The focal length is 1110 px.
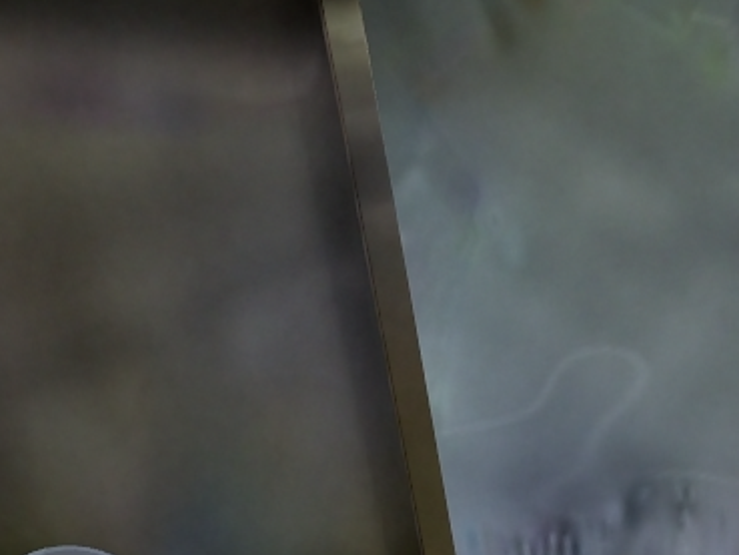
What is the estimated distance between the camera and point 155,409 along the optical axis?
37.1 cm

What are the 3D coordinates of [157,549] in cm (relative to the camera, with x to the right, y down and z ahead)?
(-7.5, 9.7, 38.8)

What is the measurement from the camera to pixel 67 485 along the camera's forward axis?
37.6cm

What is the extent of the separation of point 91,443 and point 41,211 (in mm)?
83

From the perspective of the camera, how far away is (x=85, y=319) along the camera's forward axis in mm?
358

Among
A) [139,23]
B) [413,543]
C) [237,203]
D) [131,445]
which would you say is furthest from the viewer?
[413,543]

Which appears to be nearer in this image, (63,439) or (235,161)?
(235,161)

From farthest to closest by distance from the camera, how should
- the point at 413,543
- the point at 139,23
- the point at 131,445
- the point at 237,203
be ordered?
1. the point at 413,543
2. the point at 131,445
3. the point at 237,203
4. the point at 139,23

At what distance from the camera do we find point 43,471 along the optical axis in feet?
1.226

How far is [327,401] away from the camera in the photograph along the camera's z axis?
37.7 cm

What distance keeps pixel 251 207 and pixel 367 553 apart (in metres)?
0.135

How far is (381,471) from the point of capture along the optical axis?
38.8 centimetres

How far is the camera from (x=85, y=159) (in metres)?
0.341

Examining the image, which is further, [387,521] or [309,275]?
[387,521]

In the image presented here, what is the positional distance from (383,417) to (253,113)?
113 mm

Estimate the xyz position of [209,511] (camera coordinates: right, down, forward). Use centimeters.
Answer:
(-5.6, 8.2, 38.6)

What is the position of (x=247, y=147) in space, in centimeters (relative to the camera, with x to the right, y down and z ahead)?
(-3.8, -4.1, 34.6)

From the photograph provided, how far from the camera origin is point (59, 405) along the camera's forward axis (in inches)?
14.43

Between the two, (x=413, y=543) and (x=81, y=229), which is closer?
(x=81, y=229)

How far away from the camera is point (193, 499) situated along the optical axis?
1.258ft

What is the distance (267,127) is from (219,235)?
3.8 centimetres

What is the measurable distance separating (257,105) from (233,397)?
0.099m

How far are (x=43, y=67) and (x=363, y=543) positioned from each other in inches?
7.75
